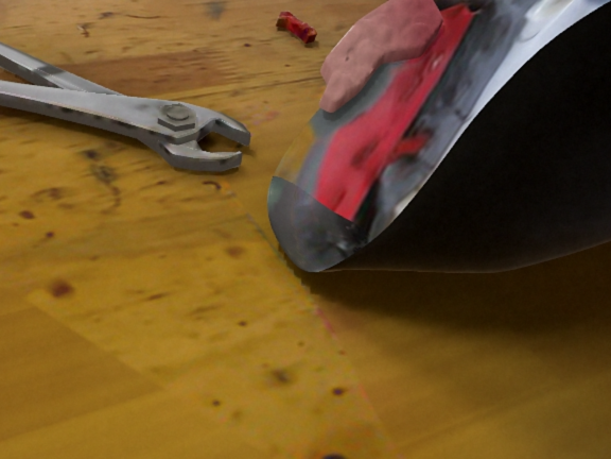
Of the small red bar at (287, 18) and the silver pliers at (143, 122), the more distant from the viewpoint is the small red bar.
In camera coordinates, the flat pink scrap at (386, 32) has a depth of 325 millimeters.
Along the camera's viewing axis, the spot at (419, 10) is 331 millimeters out.
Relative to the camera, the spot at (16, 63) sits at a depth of 352 millimeters.
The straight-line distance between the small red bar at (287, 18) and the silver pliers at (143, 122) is 120 millimeters.
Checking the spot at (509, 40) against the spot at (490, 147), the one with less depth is the spot at (490, 147).
